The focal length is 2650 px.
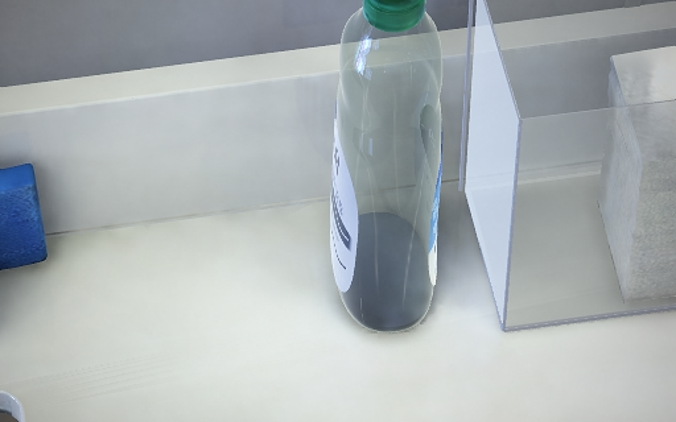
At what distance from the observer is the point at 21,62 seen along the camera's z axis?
1.328 meters

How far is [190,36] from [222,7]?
0.081ft

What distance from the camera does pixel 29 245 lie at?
1.385m

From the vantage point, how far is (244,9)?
4.353 ft

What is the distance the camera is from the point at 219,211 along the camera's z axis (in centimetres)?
142.0

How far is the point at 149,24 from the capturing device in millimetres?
1323

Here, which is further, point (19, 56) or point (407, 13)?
point (19, 56)

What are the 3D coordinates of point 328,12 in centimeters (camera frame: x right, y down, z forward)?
(-0.5, -10.0, 133.9)

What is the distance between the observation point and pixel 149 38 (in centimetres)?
133.1

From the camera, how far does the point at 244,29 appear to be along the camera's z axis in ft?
4.389

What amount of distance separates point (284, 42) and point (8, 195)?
161 millimetres

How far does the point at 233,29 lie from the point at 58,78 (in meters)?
0.092

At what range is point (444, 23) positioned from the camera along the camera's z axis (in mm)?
1360

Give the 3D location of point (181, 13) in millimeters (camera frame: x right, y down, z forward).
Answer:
(-78, -98, 1321)

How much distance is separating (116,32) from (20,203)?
0.347 ft

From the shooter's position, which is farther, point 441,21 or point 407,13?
point 441,21

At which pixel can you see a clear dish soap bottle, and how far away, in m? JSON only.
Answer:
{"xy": [380, 94], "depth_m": 1.245}
